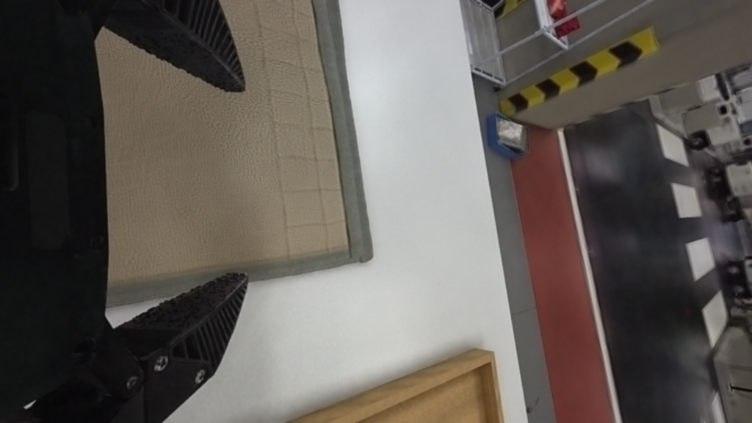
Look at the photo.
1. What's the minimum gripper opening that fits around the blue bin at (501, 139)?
around 0.19 meters
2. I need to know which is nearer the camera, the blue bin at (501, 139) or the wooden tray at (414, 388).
the wooden tray
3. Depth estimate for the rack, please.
around 1.77 meters
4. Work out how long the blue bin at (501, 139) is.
around 0.29 meters
